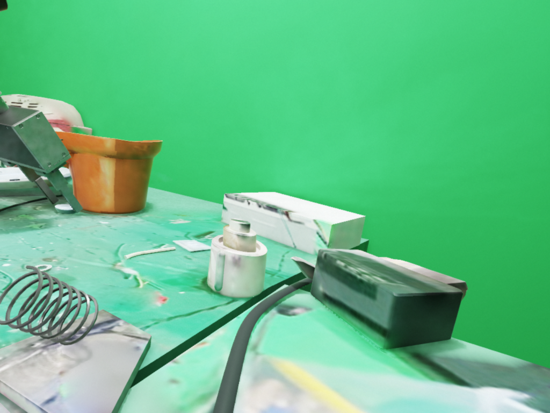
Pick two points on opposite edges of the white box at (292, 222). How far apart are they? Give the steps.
Real size ≈ 28.2 cm
Endpoints: (222, 204), (360, 241)
Apparent size = √((360 - 222)² + (241 - 204)²) = 143 px
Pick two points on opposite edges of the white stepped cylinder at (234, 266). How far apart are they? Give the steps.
Real size ≈ 6.6 cm
Endpoints: (208, 263), (265, 270)
Apparent size = √((265 - 208)² + (270 - 263)²) = 57 px
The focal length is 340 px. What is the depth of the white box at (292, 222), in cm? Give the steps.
Distance = focal length · real size / apparent size = 340 · 28.2 / 143 = 67.0 cm
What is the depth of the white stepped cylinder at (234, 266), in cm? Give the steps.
Distance = focal length · real size / apparent size = 340 · 6.6 / 57 = 39.4 cm
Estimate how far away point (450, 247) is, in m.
0.68
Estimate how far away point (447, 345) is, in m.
0.36
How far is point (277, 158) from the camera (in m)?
0.80
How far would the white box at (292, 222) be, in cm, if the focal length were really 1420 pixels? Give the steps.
Distance = focal length · real size / apparent size = 1420 · 28.2 / 143 = 280.0 cm
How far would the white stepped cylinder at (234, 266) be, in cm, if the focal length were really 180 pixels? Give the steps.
Distance = focal length · real size / apparent size = 180 · 6.6 / 57 = 20.8 cm
